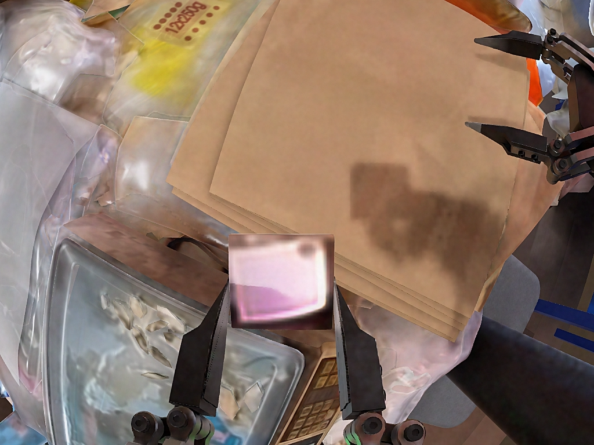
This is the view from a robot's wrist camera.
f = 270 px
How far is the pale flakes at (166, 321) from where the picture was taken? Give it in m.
0.180m

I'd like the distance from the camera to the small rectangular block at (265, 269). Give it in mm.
114mm

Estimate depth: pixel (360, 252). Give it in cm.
22.5cm

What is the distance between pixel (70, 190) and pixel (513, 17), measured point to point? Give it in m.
0.590m

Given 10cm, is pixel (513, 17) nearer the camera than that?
No

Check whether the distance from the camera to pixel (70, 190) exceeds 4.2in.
Yes

